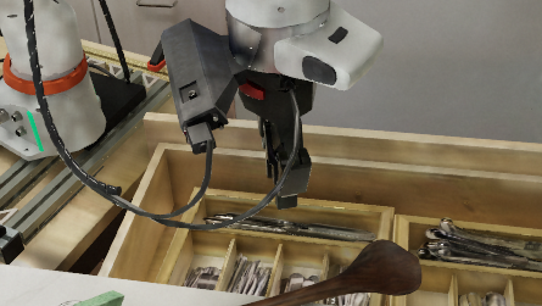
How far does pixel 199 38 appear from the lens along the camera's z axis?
26.28 inches

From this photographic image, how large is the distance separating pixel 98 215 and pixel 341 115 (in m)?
0.794

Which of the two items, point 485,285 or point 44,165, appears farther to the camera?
point 44,165

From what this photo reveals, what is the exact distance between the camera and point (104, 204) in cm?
119.7

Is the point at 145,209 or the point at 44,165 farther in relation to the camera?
the point at 44,165

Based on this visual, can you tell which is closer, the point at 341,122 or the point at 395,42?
the point at 395,42

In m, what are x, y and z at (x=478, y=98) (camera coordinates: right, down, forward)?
(0.469, -0.124, 1.724)

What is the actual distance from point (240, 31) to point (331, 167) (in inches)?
19.90

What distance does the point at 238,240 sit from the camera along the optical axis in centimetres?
106.7

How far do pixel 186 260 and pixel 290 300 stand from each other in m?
0.336

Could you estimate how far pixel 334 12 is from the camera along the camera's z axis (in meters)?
0.637

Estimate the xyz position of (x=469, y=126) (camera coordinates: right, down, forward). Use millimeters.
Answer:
(463, -63, 1775)

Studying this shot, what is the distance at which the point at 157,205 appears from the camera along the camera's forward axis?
1115 millimetres

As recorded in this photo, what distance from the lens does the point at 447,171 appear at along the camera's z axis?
3.507 ft

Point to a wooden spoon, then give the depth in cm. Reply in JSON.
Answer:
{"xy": [390, 271], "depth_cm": 79.9}

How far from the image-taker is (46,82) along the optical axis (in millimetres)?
1138

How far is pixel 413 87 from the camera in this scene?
1.733 m

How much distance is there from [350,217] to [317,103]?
733mm
